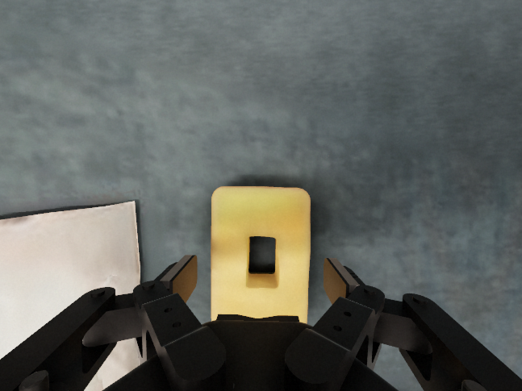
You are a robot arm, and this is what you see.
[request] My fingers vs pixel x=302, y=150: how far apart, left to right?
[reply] right 3.4 centimeters
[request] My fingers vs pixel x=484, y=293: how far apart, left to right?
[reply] right 19.3 centimeters
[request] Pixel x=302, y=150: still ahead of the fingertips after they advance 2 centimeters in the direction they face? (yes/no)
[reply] yes
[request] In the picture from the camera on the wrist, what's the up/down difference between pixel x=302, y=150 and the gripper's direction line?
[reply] up 8.4 centimeters
